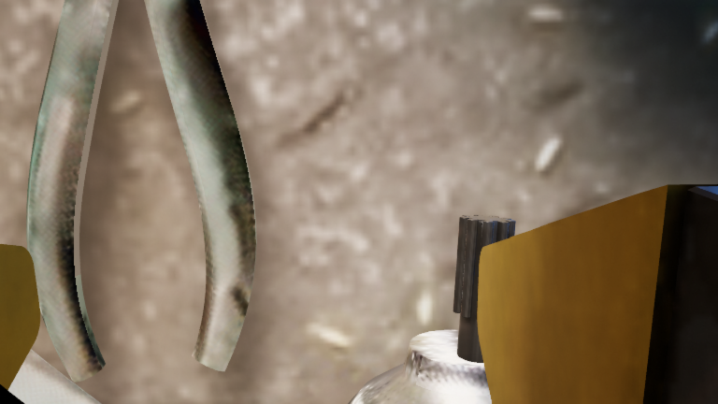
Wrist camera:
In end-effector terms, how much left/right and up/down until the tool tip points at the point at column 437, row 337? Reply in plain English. 3.4 centimeters right and 2.8 centimeters down in the gripper's own frame.
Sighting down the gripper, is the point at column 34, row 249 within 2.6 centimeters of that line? No
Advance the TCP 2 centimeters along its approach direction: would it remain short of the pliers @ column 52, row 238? Yes
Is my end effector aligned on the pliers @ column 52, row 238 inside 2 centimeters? No
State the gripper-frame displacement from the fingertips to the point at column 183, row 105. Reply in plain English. That's 2.3 centimeters left, 2.3 centimeters up and 4.5 centimeters forward.
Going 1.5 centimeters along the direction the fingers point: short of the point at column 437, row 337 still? Yes
